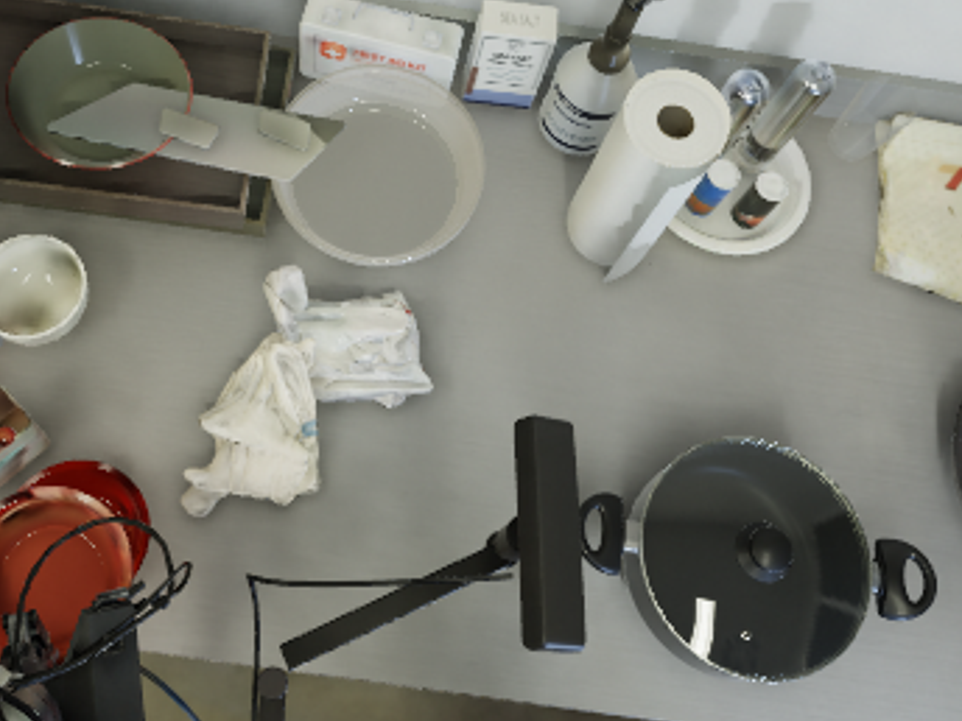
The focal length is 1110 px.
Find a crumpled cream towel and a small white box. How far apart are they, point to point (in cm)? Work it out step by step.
Crumpled cream towel: pixel (278, 434), depth: about 124.8 cm
Small white box: pixel (384, 40), depth: about 136.9 cm
Difference in the image plane: about 47.6 cm
Depth difference = 136.9 - 124.8 = 12.1 cm
Total distance = sqrt(difference in the image plane^2 + depth difference^2) = sqrt(47.6^2 + 12.1^2) = 49.1 cm
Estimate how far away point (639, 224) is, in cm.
128.7
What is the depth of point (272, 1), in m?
1.436
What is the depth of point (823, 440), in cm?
133.7
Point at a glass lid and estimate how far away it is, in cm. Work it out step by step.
Location: (739, 504)
Opposite edges: (755, 439), (755, 681)
Size in pixels = 681 - 439 = 242 px
True size: about 24.4 cm
Depth = focal length * true size / size in pixels = 1110 * 24.4 / 242 = 111.9 cm
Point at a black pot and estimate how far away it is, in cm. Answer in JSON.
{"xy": [616, 532], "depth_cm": 116.3}
